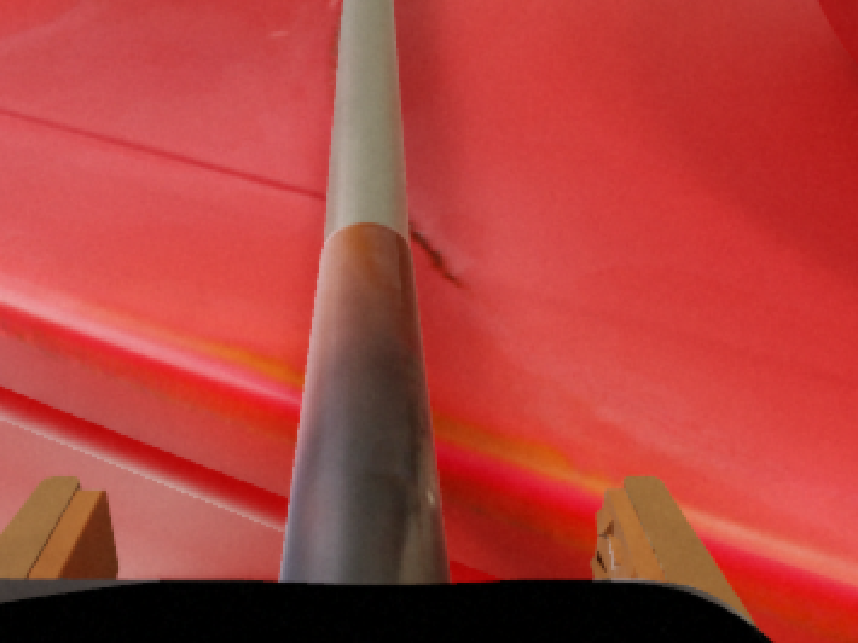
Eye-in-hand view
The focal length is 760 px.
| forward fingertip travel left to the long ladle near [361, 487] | 3.8 centimeters |
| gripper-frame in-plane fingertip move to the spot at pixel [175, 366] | Left 5.0 centimeters, down 3.7 centimeters |
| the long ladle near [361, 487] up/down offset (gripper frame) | Down 2.5 centimeters |
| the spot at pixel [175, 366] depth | 19.5 centimeters |
